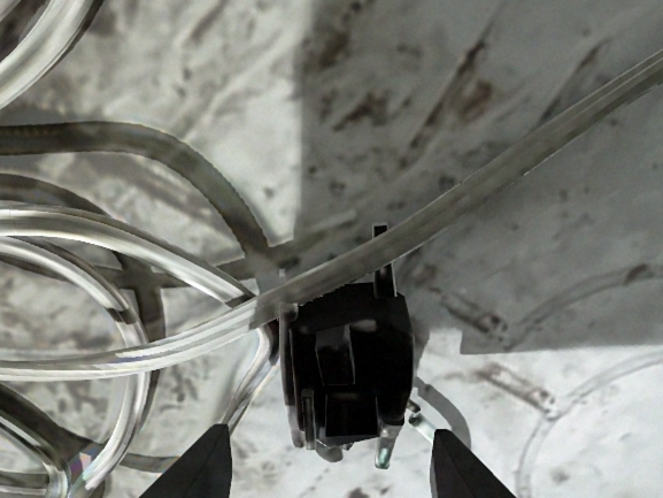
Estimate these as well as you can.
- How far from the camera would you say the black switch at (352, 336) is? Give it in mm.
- 101mm
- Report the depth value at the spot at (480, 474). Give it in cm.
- 8.1cm
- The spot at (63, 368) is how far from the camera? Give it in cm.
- 10.1cm
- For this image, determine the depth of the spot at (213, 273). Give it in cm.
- 10.1cm
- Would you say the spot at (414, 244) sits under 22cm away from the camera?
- yes
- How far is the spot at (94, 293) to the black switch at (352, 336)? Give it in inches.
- 2.3in
